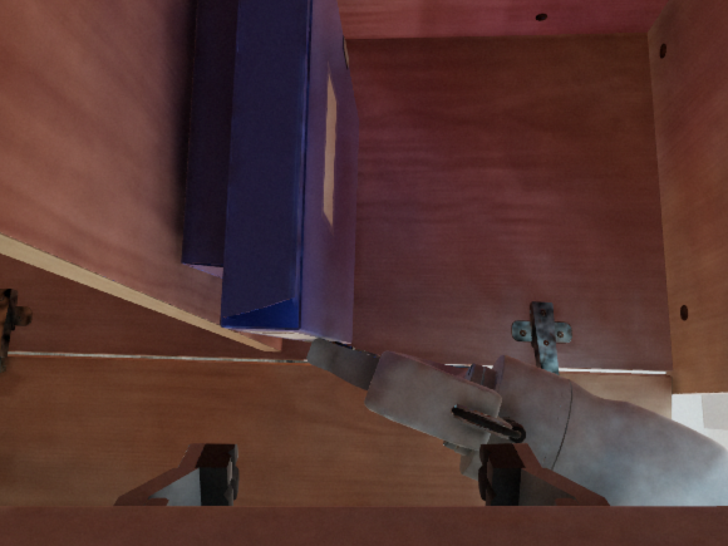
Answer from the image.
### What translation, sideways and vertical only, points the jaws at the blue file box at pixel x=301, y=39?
Left: 1.0 in; up: 5.9 in.

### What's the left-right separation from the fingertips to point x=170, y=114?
Left: 3.9 in.

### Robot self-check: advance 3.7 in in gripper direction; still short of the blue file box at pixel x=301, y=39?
Yep.

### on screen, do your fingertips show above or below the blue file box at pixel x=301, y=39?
Below.

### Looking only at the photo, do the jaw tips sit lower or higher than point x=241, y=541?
Higher.

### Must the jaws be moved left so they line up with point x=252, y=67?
Yep.

